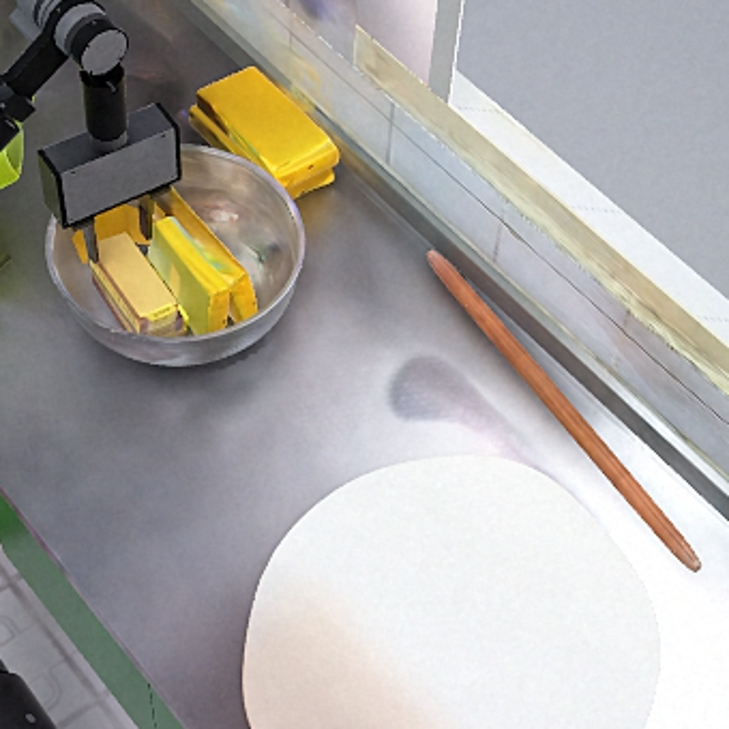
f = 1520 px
- Which of the two, the yellow pack at (239, 108) or the round white dough sheet at (502, 715), is further from the camera?
- I'd go with the yellow pack.
- At what distance from the camera does the long brown wooden rolling pin at (601, 457) appear? Roughly is fine.
- Maybe 6 ft.
- What's the distance to the spot at pixel (189, 37) from the camera position? Roughly is fine.
- Roughly 7 ft.
- How far away does the spot at pixel (545, 498) sit from the point where this was shot? Roughly is fine.
- I'd estimate 6 ft.
